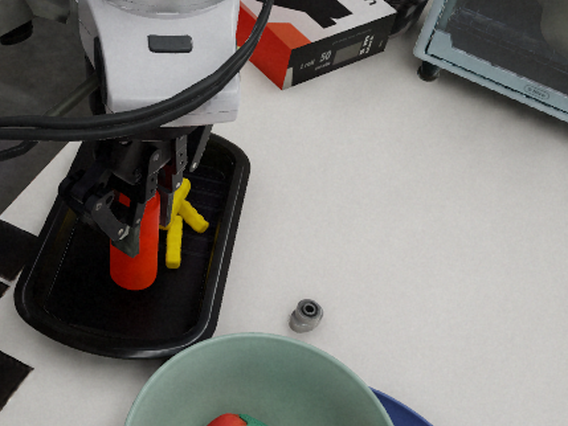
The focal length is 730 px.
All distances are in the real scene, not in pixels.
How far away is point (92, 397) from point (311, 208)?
271 mm

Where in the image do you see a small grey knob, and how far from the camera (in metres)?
(309,312), 0.581 metres

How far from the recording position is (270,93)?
2.567 ft

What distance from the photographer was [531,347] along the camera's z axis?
2.050 feet

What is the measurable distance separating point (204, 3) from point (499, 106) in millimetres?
572

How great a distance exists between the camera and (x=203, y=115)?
13.18 inches

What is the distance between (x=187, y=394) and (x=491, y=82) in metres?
0.51

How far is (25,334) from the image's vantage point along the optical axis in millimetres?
540

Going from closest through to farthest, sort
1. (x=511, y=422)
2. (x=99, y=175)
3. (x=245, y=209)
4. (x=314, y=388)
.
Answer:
(x=99, y=175)
(x=314, y=388)
(x=511, y=422)
(x=245, y=209)

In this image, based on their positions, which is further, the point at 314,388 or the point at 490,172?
the point at 490,172

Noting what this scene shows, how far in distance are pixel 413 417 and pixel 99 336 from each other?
230 millimetres

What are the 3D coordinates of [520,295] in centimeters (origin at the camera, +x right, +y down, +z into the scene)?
(21.0, 7.4, 66.0)

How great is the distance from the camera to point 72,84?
6.159 feet

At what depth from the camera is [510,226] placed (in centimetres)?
71.6

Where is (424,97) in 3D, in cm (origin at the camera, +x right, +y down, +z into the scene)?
(15.7, -13.0, 82.7)

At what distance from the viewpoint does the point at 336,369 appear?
46.7cm

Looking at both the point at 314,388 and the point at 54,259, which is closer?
the point at 314,388

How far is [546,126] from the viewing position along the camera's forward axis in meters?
0.83
